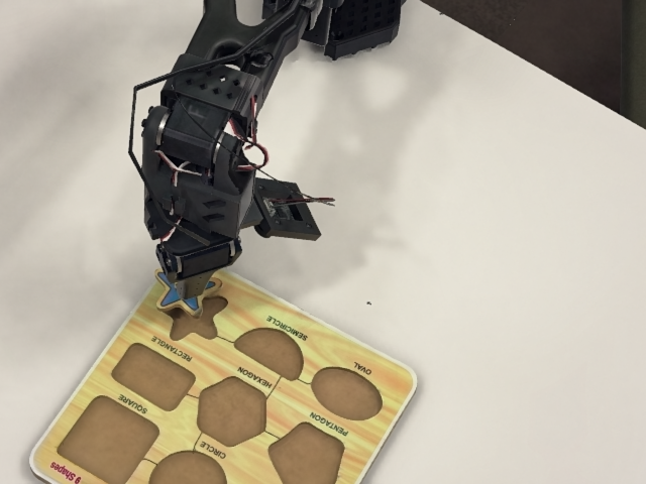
[request] I'm trying to figure out if point 189,113 or point 40,172 is closer to the camera. Which?
[reply] point 189,113
[request] Find the distance between point 136,357 and point 189,113. Report lengths in inches.
[reply] 8.4
[request] What depth would a depth sensor at the camera report for point 488,406, in inches?
[reply] 43.2
[request] Is point 136,357 more than 18 inches from where the picture was taken? Write 1 for yes and 0 for no.
[reply] 1
